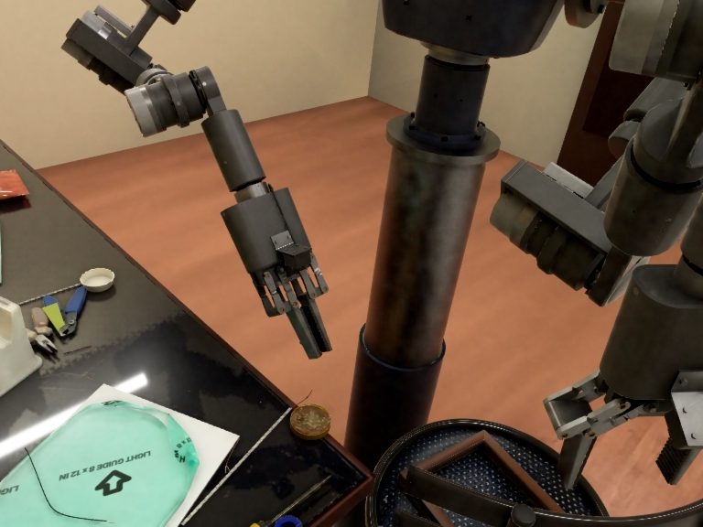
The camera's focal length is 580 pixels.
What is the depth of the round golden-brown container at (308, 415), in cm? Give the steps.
True span ≈ 5.2 cm
Edges: (290, 422), (331, 422)
Span in pixels = 331 - 290 = 41 px
Distance = focal length * true span / span in pixels = 580 * 5.2 / 41 = 73.6 cm
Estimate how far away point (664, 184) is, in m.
0.382
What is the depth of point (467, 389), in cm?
220.8
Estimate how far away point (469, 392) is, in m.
2.197
